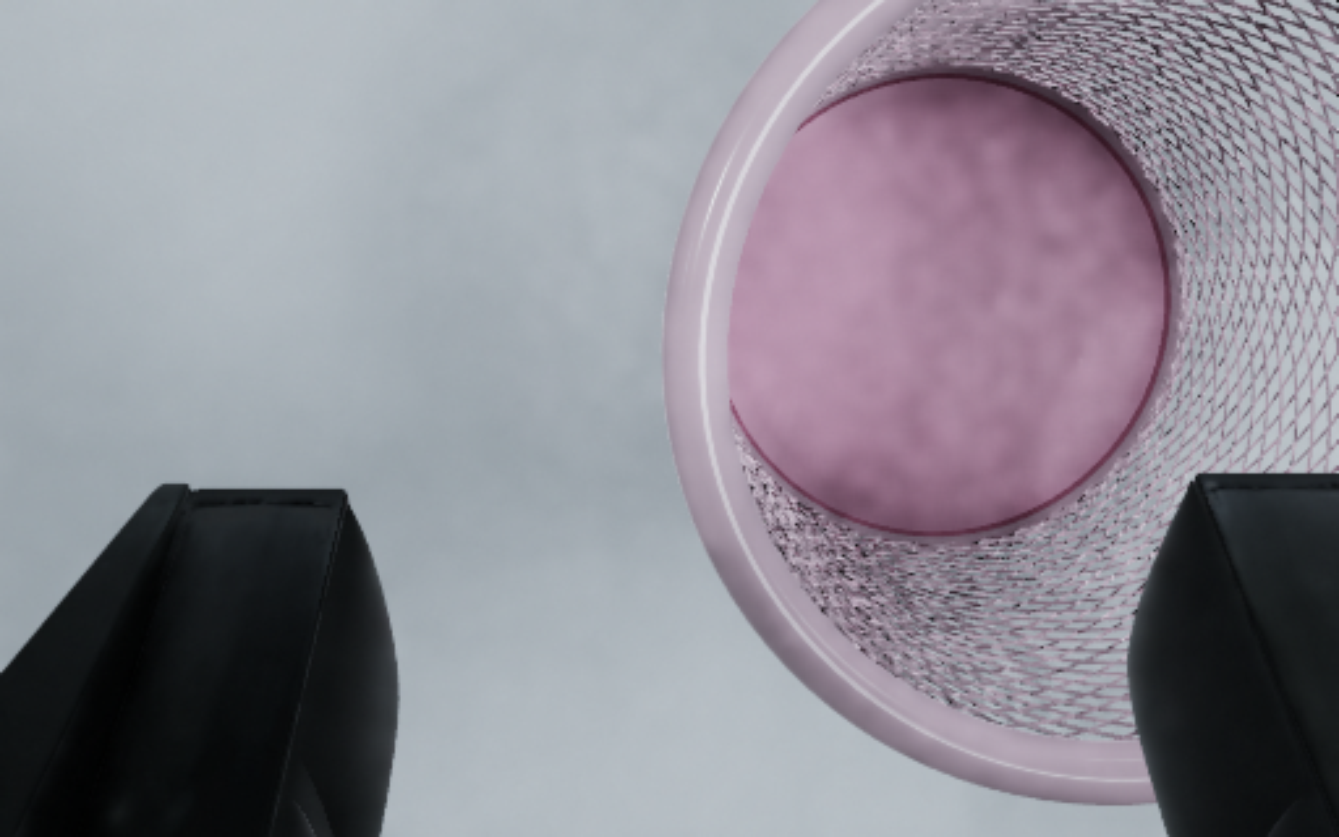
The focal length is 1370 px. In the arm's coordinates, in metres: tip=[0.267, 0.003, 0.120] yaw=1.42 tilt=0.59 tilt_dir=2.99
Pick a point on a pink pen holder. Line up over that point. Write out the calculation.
Pink pen holder: at (916, 380)
Spot straight below the gripper: (735, 486)
Gap right in the image ~ 0.034 m
Gap up in the image ~ 0.001 m
Image right, in the arm's axes = (cos(yaw), sin(yaw)) = (cos(1.42), sin(1.42)) = (0.150, 0.989)
Image up, in the arm's axes = (-sin(yaw), cos(yaw)) = (-0.989, 0.150)
Move = gap right * image right + gap up * image up = 0.034 * (0.150, 0.989) + 0.001 * (-0.989, 0.150) = (0.004, 0.034) m
Target = tip + move = (0.267, 0.003) + (0.004, 0.034) = (0.271, 0.037) m
Length of the move = sqrt(0.004**2 + 0.034**2) = 0.034 m
Lined up before the move (within 0.02 m)? 0.034 >= 0.02, so no
